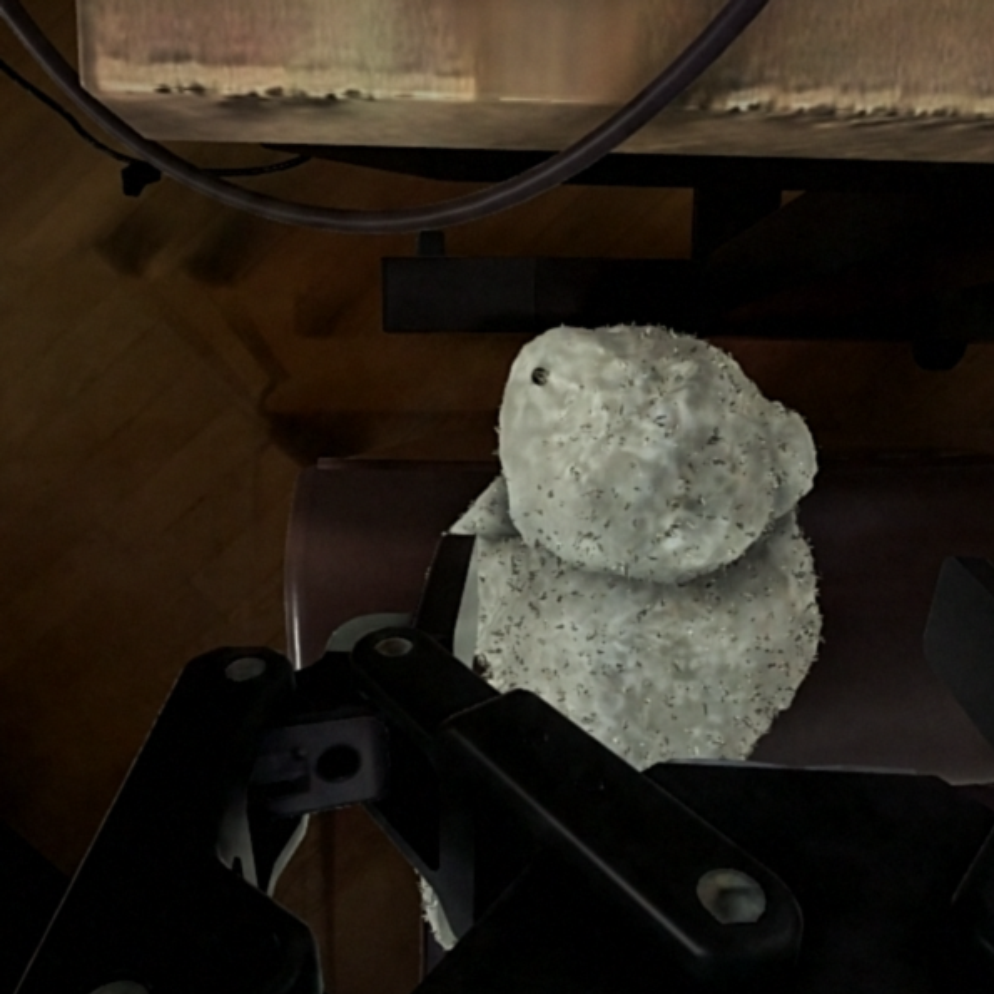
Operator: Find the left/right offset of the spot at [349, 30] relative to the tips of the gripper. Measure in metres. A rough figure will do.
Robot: 0.07 m left
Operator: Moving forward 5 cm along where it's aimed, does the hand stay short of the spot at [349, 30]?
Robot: no
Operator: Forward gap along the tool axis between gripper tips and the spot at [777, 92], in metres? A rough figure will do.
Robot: 0.03 m
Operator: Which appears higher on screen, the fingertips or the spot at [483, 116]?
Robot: the spot at [483, 116]
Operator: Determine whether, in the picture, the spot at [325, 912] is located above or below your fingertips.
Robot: below
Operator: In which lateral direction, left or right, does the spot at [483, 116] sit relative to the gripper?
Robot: left
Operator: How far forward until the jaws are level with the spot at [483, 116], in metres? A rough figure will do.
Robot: 0.03 m
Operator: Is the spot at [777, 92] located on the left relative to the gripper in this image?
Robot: no
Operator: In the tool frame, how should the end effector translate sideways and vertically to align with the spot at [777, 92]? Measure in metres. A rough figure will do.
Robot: 0.01 m right; 0.08 m up
